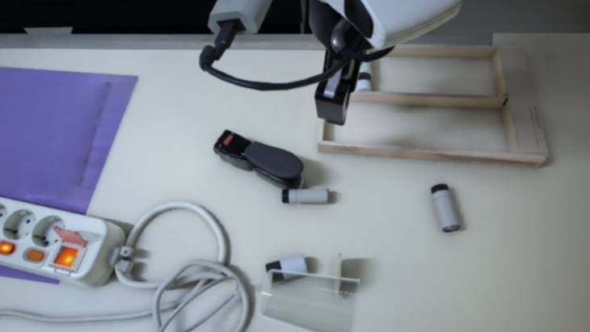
If you measured straight from the light grey cable at pixel (136, 313) to the white power strip at pixel (13, 235) with a ruler, what would you get? I need it in inches. Round it. -> around 8 in
From where this photo was taken, how far away is the light wooden divided tray at pixel (490, 94)? I need it in inches. Round it. -> around 22 in
From the camera's point of view, which is nearer: the clear container at pixel (330, 317) or the white power strip at pixel (13, 235)? -> the clear container
9.6 in: is the spot at (388, 107) farther than that from the camera? -> yep
Using depth, how far is the spot at (203, 279) from the light wooden divided tray at pixel (490, 94)? I need it in inches. Round it. -> around 18 in
the light grey cable at pixel (136, 313) vs the spot at (107, 132), which is further away -> the spot at (107, 132)
